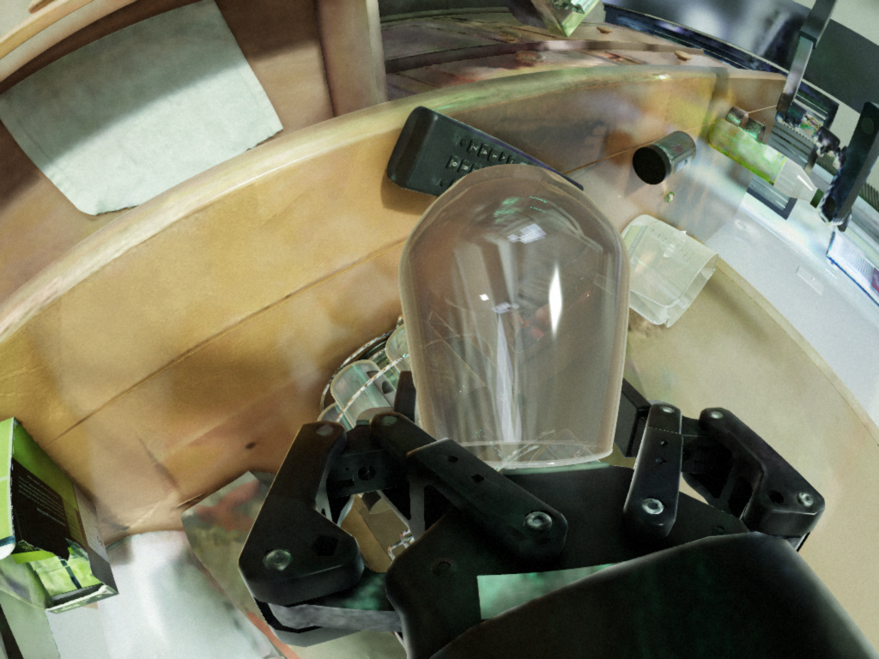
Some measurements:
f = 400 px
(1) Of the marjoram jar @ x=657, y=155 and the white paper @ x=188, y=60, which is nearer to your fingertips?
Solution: Pretty sure it's the marjoram jar.
